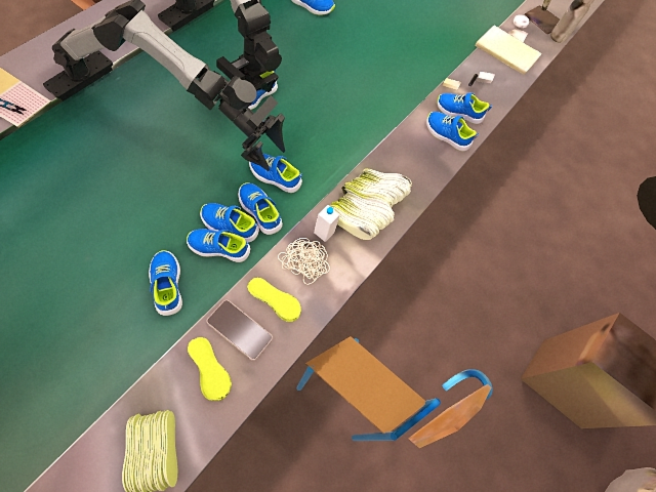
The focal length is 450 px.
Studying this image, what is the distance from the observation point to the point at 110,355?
1.083m

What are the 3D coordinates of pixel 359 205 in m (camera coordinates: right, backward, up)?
(0.087, -1.248, 0.113)

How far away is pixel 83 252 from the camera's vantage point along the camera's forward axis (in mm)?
1176

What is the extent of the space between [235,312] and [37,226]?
58.3 cm

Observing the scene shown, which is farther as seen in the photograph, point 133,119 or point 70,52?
point 133,119

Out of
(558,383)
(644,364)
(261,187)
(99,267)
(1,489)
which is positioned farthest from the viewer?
(558,383)

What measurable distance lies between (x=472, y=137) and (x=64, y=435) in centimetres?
134.2

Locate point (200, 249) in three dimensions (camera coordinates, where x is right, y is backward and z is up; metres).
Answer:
(-0.337, -1.185, -0.009)

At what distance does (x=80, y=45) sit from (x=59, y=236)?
19.87 inches

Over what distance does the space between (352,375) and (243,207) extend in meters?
0.585

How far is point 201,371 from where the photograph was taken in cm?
104.4

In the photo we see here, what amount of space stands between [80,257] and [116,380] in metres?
0.339

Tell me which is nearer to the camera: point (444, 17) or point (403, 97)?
point (403, 97)

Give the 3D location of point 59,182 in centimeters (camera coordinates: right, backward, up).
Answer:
(-74.4, -124.6, 17.5)

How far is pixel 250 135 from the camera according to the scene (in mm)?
1158

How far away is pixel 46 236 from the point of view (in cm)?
118.1

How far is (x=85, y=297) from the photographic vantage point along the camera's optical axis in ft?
3.708

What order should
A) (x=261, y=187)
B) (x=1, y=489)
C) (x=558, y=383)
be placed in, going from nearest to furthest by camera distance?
(x=1, y=489) → (x=261, y=187) → (x=558, y=383)

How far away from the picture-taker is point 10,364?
1.048 metres

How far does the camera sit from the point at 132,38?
1.051 metres

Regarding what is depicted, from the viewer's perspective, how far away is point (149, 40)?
3.428 ft

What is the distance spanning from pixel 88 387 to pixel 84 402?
0.105 ft

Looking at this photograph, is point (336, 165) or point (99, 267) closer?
point (99, 267)
